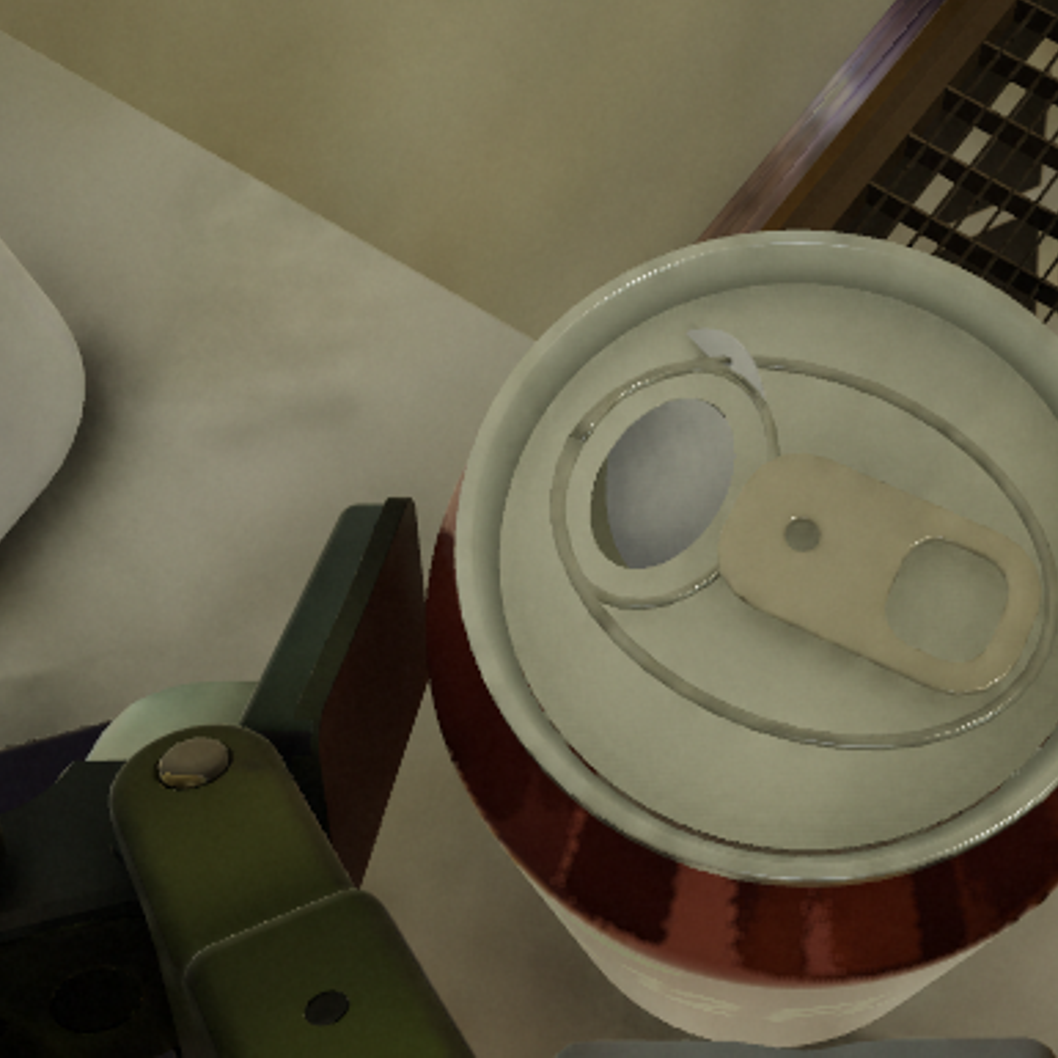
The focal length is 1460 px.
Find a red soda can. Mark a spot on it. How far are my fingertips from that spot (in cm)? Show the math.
Where the fingertips would meet: at (778, 539), depth ≈ 15.7 cm
Red soda can: at (875, 757), depth ≈ 10.9 cm
Ahead = object depth - fingertip depth = 10.9 - 15.7 = -4.8 cm
Right of the fingertips ≈ 0.6 cm
Down from the fingertips ≈ 1.4 cm
Total distance = √(ahead² + right² + down²) = √((-4.8)² + 0.6² + 1.4²) = 5.0 cm
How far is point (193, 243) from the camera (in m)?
0.268
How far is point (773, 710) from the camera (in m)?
0.111
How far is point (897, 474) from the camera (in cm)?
11.9
